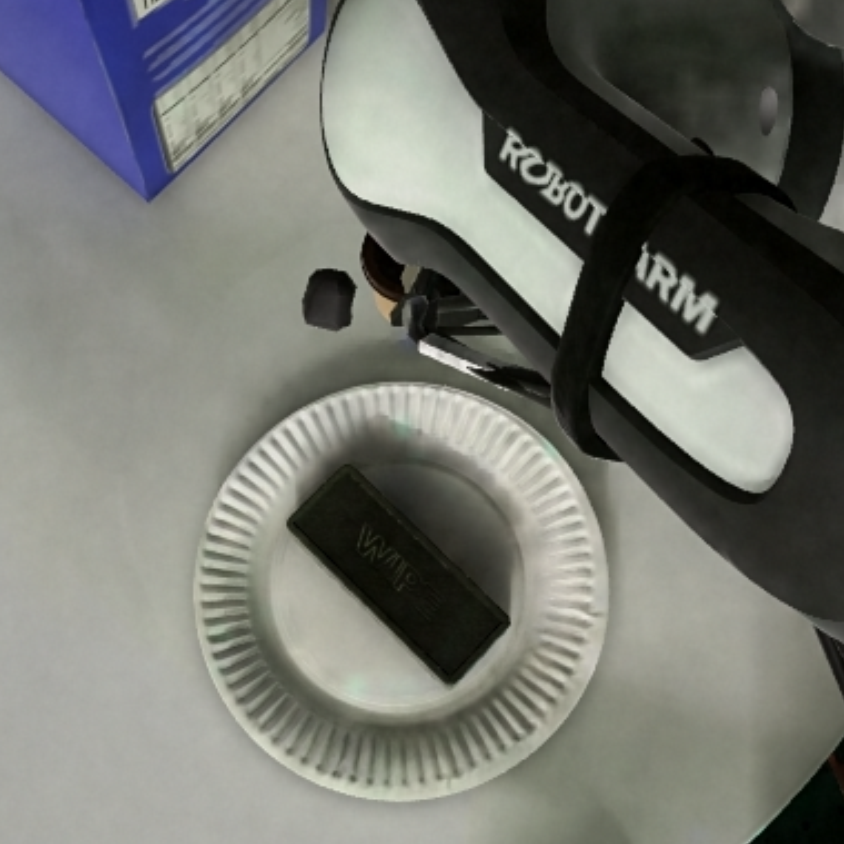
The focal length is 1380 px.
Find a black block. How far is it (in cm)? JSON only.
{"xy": [385, 571], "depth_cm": 73.8}
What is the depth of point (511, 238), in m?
0.319
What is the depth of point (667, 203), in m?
0.275
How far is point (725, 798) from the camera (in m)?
0.752
